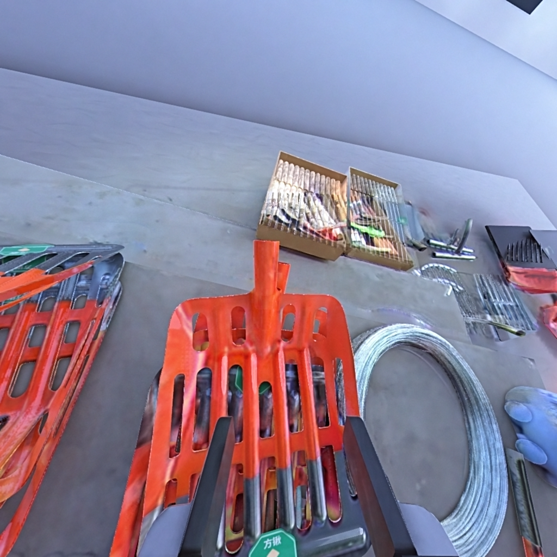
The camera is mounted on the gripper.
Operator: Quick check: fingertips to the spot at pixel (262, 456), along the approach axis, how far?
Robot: about 10.7 centimetres
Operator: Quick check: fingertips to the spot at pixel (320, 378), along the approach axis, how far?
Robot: about 19.1 centimetres
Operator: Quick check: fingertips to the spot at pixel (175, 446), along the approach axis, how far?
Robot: about 11.1 centimetres
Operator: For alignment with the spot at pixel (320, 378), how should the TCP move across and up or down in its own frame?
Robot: 7.5 centimetres to the right; 17.9 centimetres down
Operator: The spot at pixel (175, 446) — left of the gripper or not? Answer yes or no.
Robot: yes
